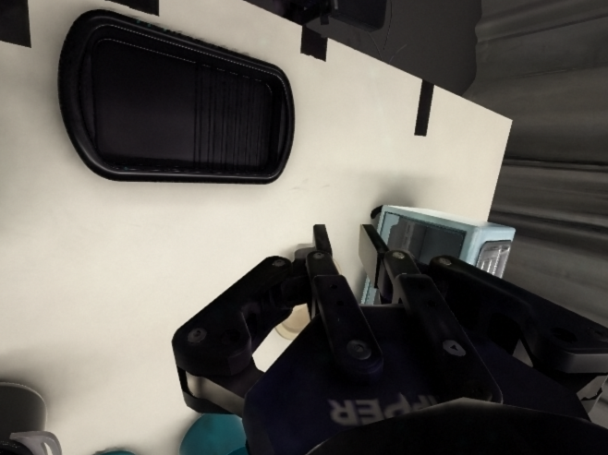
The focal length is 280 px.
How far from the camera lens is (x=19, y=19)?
0.219m

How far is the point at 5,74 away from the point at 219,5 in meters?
0.222

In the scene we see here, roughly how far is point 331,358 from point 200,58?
0.341 m

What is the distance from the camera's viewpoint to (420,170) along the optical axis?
66.8 centimetres

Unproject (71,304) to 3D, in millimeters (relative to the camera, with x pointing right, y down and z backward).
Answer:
(-257, 84, -299)

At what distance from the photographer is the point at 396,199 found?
2.092 feet

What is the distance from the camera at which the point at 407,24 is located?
1615mm

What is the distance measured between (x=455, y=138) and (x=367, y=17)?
1.277 ft

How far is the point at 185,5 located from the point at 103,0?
0.079 m

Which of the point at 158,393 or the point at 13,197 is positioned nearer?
the point at 13,197

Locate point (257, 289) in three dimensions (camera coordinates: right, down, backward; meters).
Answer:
(-0.018, 0.023, -0.104)

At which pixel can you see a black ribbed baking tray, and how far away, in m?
[172,119], 0.311 m

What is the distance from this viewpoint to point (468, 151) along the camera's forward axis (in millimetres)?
794

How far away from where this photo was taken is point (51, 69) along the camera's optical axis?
9.43 inches

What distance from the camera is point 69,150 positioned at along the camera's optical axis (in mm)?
263

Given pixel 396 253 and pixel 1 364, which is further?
pixel 1 364

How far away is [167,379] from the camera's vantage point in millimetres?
398

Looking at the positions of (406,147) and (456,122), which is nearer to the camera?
(406,147)
